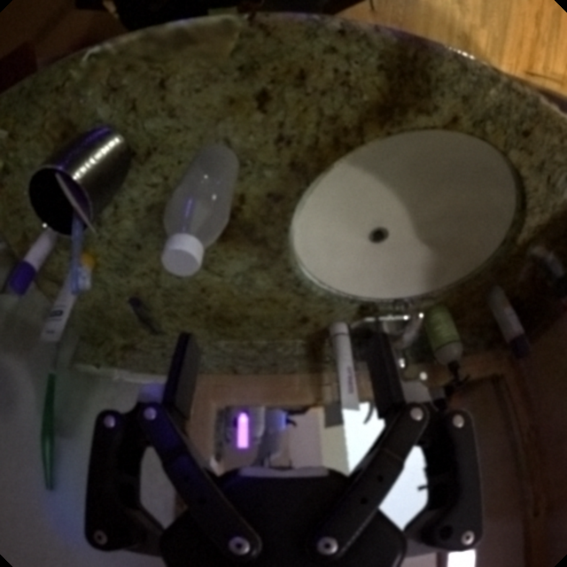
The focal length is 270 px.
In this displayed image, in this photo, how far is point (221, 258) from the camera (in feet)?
1.260

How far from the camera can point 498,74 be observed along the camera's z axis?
0.171 meters

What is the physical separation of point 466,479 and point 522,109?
1.306ft

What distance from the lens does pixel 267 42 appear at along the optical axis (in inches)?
6.96

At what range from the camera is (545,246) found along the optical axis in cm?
37.3

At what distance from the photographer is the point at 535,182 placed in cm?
27.1

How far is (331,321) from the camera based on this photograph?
1.712 ft

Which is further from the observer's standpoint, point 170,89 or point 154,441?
point 170,89

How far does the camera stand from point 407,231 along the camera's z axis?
554 millimetres

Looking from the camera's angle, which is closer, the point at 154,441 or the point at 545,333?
the point at 154,441

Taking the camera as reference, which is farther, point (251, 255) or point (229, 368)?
point (229, 368)

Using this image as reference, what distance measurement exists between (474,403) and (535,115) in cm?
59.3

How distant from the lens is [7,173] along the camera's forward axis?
222 millimetres

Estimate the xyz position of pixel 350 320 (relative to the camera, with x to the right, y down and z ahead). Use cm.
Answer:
(13.3, 7.3, 52.3)

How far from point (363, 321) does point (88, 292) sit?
54.5cm

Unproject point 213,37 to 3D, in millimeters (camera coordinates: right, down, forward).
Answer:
(-64, -225, 169)

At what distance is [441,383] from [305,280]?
405mm

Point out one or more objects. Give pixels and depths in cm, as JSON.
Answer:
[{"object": "white squeeze tube", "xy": [60, 314], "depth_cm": 28.4}, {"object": "clear bottle", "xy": [205, 204], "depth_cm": 18.3}, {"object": "soap pump bottle", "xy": [443, 352], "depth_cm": 44.3}, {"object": "silver cup", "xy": [103, 180], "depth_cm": 19.0}]
